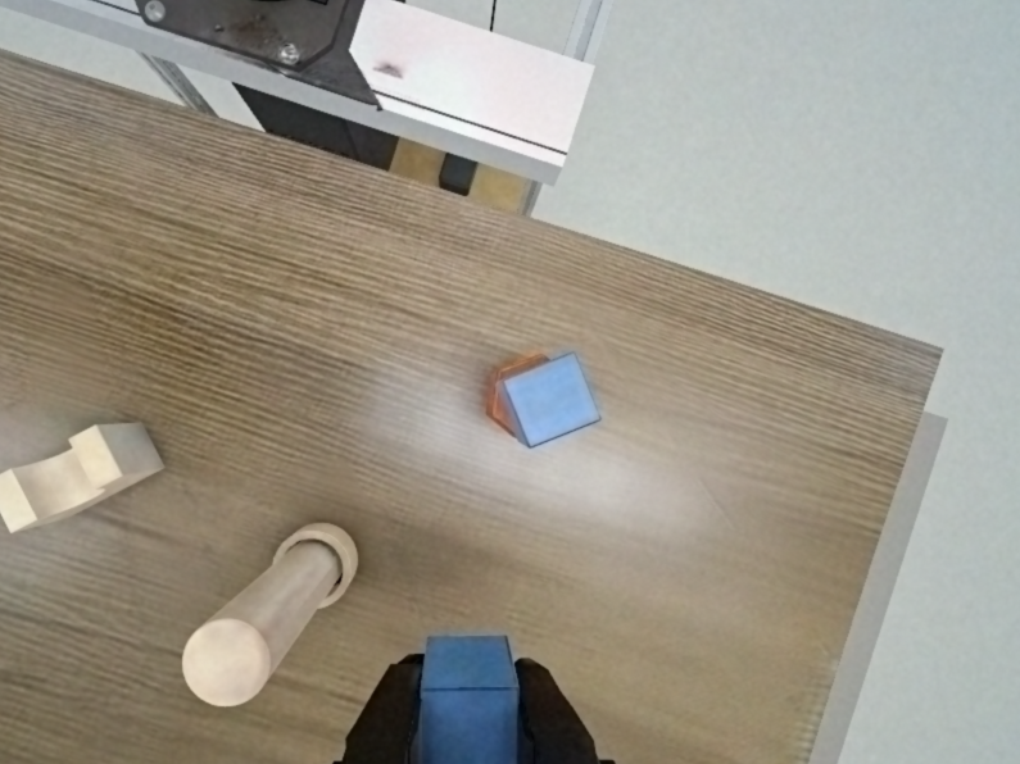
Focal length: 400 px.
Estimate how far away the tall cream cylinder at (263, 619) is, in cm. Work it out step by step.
Actual size ≈ 2.8 cm
Edge pixels: (238, 594), (290, 647)
Size in pixels = sqrt((290 - 238)^2 + (647 - 594)^2) = 74 px
Depth = focal length * actual size / size in pixels = 400 * 2.8 / 74 = 15.1 cm
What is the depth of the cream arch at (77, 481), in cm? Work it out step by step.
Actual size ≈ 3.2 cm
Edge pixels: (63, 452), (90, 506)
Size in pixels = sqrt((90 - 63)^2 + (506 - 452)^2) = 60 px
Depth = focal length * actual size / size in pixels = 400 * 3.2 / 60 = 21.3 cm
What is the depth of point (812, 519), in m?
0.222
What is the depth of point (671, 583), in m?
0.222
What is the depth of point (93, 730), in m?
0.222
